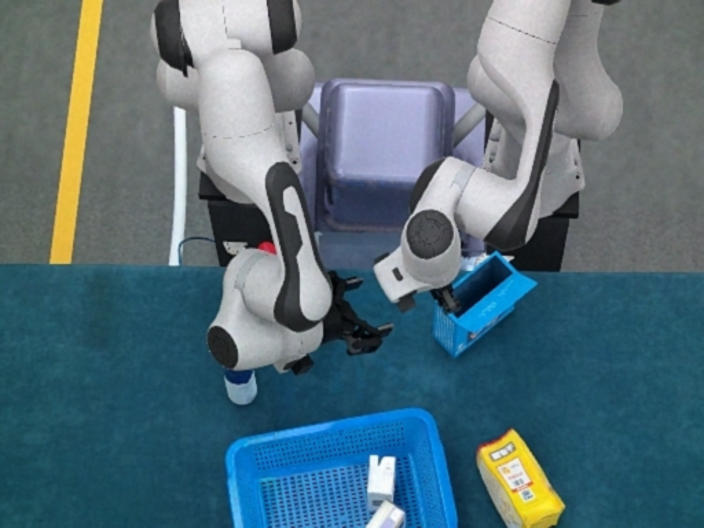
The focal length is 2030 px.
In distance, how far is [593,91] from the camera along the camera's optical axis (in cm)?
321.5

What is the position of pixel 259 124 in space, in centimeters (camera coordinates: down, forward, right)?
(-20.0, 292.1, -13.3)

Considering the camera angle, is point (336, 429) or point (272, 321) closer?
point (272, 321)

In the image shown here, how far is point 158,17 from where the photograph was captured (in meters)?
2.947

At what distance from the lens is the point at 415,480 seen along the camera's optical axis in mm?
3390

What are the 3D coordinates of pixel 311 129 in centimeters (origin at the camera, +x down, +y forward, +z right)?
(-25.5, 386.7, -7.7)

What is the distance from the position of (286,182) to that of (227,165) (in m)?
0.089

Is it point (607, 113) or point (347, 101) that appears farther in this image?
point (347, 101)

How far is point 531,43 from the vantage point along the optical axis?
114.80 inches

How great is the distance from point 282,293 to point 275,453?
459mm

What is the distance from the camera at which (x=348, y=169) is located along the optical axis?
3.593 metres

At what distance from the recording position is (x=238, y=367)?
10.008ft

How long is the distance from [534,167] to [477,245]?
1.001 metres

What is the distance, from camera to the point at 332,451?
11.075 ft

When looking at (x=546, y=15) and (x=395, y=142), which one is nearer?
(x=546, y=15)

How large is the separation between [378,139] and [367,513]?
0.681m

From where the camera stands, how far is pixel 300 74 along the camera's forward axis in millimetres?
3261

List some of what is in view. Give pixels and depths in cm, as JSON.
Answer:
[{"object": "blue white cylindrical container", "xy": [248, 392], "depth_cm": 340.4}, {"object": "blue snack box", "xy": [479, 303], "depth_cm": 334.4}, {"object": "yellow snack bag", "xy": [532, 508], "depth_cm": 326.6}, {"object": "blue basket", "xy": [422, 422], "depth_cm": 332.9}, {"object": "white drink carton", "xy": [381, 487], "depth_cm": 327.8}]
